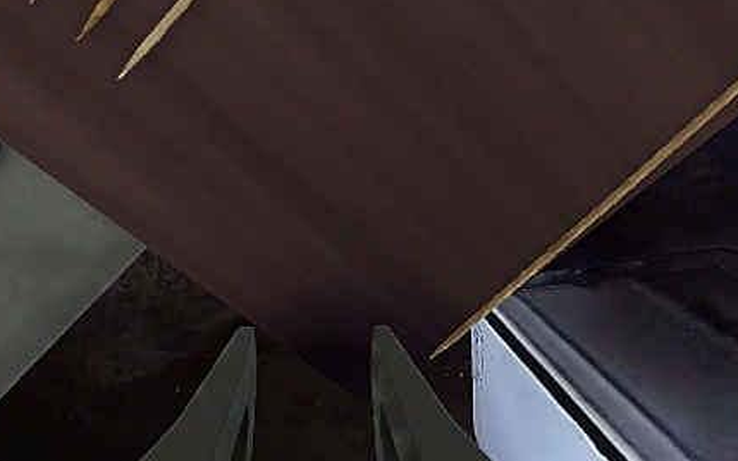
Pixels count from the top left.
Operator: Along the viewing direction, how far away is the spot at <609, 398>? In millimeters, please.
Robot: It's 513 millimeters away.
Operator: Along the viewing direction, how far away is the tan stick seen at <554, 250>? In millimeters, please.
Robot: It's 267 millimeters away.
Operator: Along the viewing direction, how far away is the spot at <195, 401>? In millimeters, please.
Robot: It's 87 millimeters away.
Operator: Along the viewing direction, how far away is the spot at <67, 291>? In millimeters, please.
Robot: It's 432 millimeters away.
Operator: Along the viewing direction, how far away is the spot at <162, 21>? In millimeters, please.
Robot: It's 189 millimeters away.
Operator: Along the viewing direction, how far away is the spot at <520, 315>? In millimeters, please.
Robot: It's 611 millimeters away.
